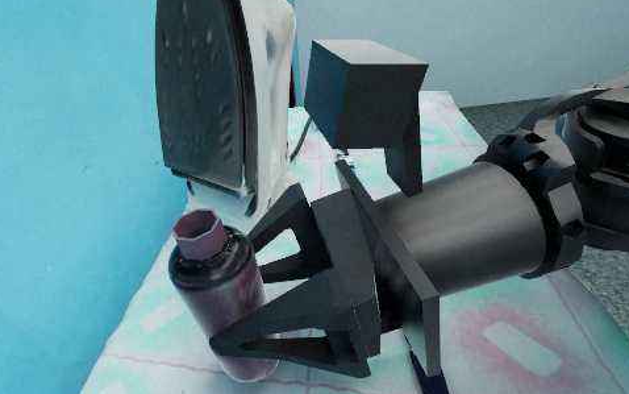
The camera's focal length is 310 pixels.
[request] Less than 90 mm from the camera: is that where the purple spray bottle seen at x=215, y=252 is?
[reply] no
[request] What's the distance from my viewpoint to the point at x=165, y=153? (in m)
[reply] About 0.310 m.
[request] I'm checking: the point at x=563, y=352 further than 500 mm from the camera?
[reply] no
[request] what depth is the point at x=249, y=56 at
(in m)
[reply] 0.249 m from the camera.
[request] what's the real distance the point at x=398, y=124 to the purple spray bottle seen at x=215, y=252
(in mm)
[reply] My estimate is 86 mm.
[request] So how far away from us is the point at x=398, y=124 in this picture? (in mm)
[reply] Close to 106 mm.
